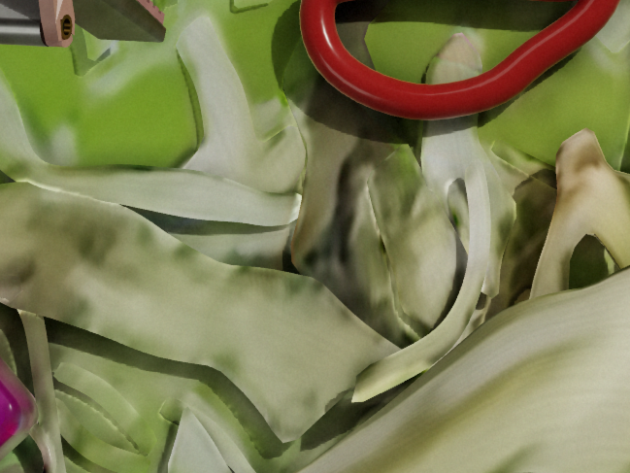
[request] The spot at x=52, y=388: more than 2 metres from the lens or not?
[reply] nope
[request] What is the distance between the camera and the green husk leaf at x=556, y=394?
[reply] 0.668 metres
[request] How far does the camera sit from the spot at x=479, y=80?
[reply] 0.728 metres
